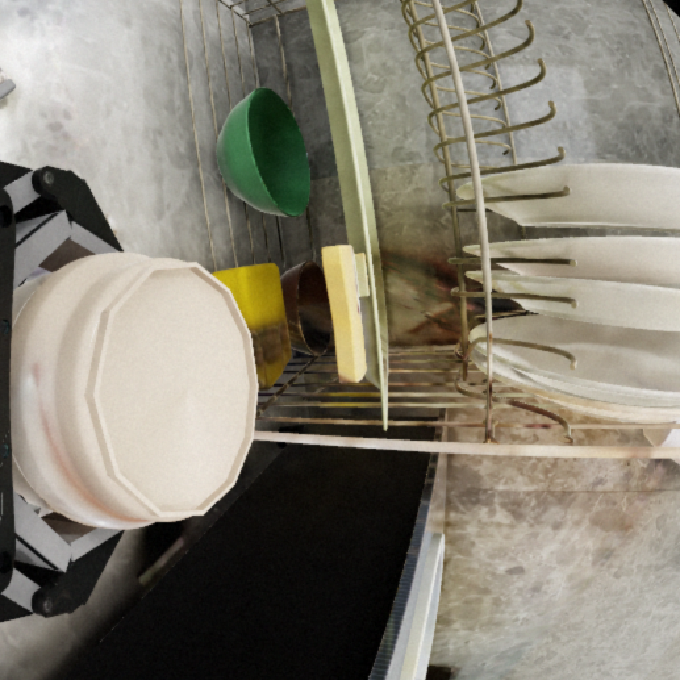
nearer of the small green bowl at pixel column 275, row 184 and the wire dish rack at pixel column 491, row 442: the wire dish rack
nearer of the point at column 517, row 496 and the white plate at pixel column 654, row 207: the white plate at pixel column 654, row 207
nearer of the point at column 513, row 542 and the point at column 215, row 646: the point at column 215, row 646
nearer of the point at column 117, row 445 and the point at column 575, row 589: the point at column 117, row 445
